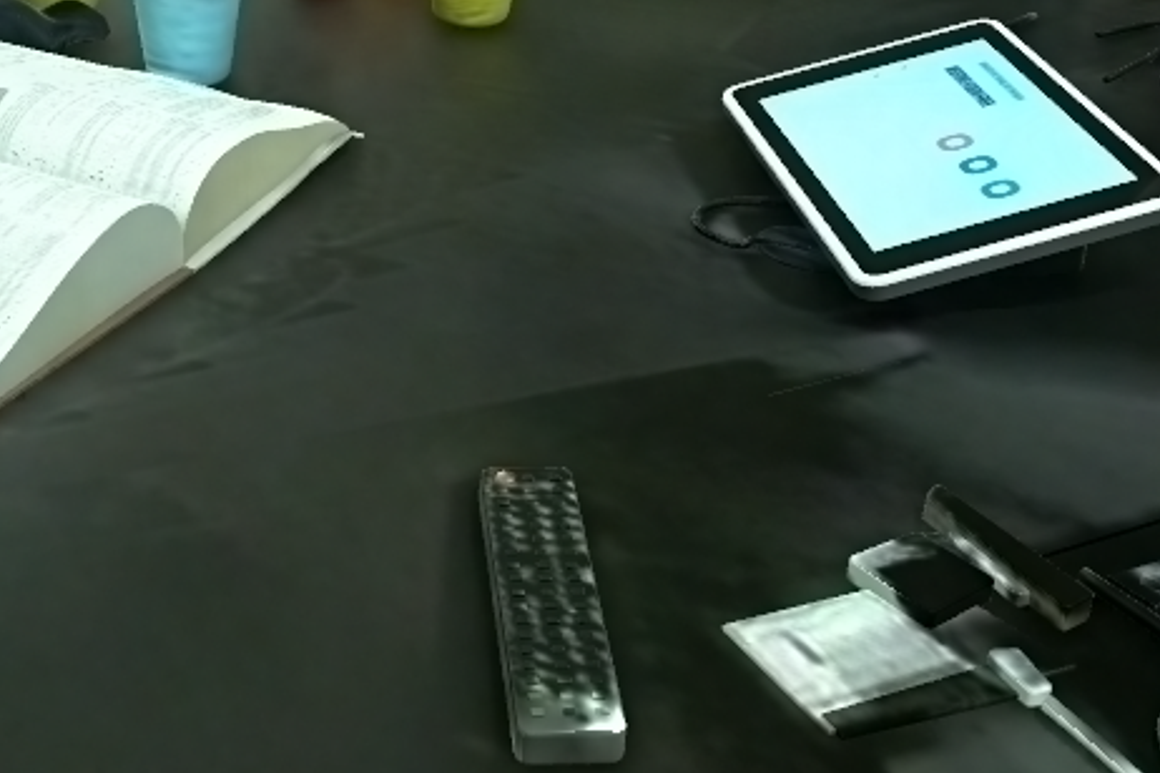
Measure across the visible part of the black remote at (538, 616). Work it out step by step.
Physical span ≈ 4.3 cm
Opposite edges: (497, 622), (599, 608)
Span in pixels = √((599 - 497)² + (622 - 608)²) = 103 px
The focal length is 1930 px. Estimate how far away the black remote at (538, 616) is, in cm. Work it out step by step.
Depth = focal length · physical span / span in pixels = 1930 · 4.3 / 103 = 80.6 cm
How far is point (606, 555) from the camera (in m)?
0.853
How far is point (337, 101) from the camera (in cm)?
129.6
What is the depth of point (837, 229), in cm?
108.0
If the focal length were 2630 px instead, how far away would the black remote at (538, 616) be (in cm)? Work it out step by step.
Depth = focal length · physical span / span in pixels = 2630 · 4.3 / 103 = 109.8 cm
